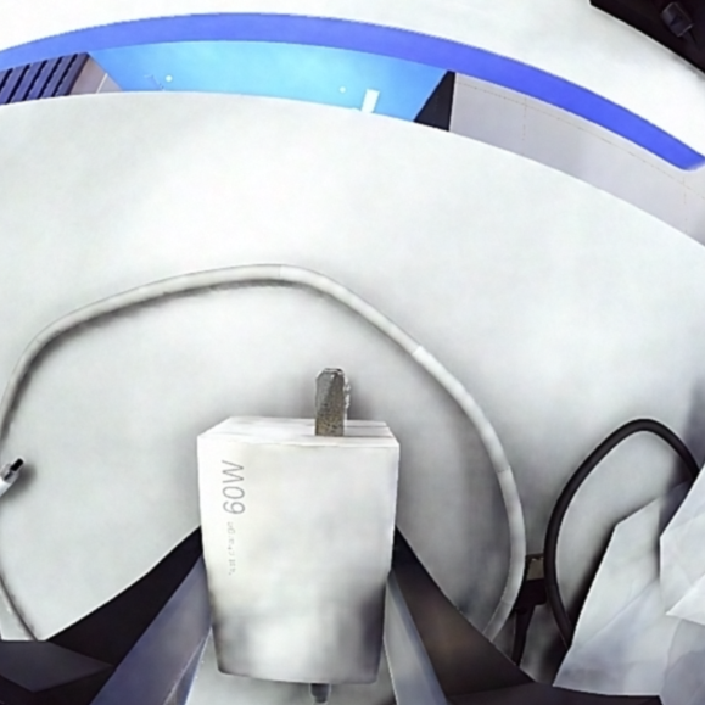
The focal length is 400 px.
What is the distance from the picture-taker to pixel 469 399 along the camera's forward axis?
105 mm

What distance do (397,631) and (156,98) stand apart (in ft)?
0.563

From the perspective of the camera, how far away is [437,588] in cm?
7.3

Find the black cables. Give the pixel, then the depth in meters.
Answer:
(536, 569), 0.107 meters

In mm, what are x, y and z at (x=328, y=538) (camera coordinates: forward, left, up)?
(78, 5, -39)

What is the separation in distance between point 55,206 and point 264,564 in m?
0.134

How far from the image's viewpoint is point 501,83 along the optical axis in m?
0.136

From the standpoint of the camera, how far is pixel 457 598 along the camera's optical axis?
0.112m

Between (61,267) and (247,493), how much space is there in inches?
3.96

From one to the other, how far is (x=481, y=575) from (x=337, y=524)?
0.222ft

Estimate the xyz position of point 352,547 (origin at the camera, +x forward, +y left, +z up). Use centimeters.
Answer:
(7.8, 0.0, -4.1)

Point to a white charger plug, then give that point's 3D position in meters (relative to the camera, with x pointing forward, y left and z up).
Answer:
(287,602), at (0.077, 0.014, -0.056)

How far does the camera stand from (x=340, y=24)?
120 mm

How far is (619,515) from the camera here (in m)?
0.114

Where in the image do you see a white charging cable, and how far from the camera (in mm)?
(498,453), 102 mm

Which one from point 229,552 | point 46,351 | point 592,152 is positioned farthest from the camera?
point 592,152

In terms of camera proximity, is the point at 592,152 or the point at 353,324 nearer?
the point at 353,324

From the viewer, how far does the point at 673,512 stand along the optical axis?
0.109 meters

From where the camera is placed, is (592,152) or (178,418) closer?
(178,418)

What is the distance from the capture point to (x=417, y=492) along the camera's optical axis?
0.111 m
